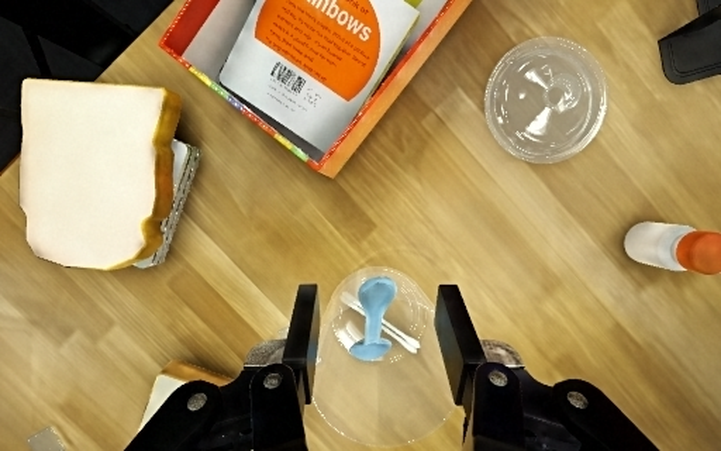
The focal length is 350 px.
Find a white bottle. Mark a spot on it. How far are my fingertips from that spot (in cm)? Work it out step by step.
Where the fingertips would meet: at (377, 299), depth ≈ 14.1 cm
White bottle: at (661, 244), depth ≈ 24.7 cm
Ahead = object depth - fingertip depth = 24.7 - 14.1 = 10.6 cm
Right of the fingertips ≈ 20.7 cm
Down from the fingertips ≈ -1.6 cm
Distance = √(ahead² + right² + down²) = √(10.6² + 20.7² + (-1.6)²) = 23.3 cm
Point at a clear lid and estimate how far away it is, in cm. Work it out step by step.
Pixel: (558, 120)
Opposite edges: (546, 36), (546, 163)
Size in pixels = 163 - 36 = 127 px
True size ≈ 9.3 cm
Distance from the camera = focal length · true size / size in pixels = 350 · 9.3 / 127 = 25.6 cm
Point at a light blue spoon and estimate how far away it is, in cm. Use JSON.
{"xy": [373, 309], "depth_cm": 19.3}
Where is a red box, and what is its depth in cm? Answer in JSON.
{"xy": [207, 24], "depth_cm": 19.8}
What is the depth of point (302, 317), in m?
0.118
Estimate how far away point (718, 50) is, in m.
0.268
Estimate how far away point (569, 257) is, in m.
0.284
